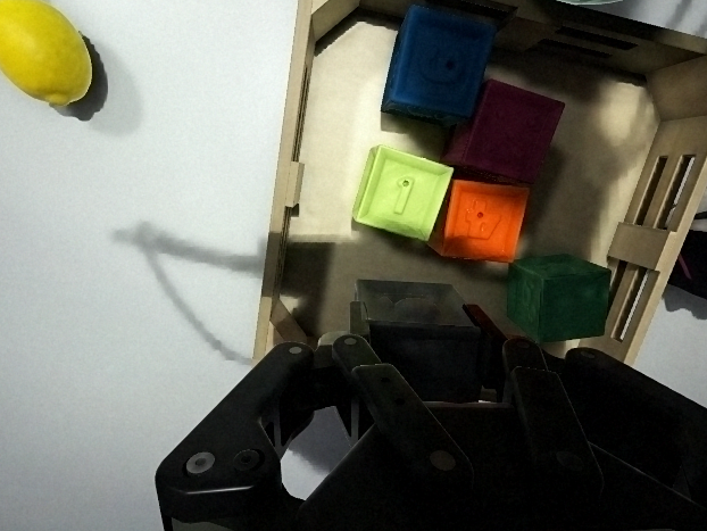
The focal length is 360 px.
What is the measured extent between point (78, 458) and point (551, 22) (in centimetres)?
53.2

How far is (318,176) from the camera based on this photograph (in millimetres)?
287

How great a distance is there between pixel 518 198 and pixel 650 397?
174 mm

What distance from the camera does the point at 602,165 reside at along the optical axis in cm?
29.5

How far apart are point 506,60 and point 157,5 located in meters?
0.259

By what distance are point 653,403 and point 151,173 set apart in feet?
1.069

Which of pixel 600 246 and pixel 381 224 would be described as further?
pixel 600 246

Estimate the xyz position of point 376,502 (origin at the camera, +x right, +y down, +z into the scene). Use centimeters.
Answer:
(0.4, 4.5, 6.8)

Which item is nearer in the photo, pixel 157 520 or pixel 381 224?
pixel 381 224

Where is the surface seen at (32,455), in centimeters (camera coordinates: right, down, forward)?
(-30.9, 18.3, 34.5)

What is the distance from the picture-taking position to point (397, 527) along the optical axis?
0.208 feet

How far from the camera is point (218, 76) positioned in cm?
27.0

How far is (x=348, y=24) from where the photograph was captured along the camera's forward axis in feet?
0.853

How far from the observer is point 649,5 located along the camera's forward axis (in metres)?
0.271

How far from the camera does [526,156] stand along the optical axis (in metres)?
0.240

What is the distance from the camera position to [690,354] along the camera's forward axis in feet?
1.156
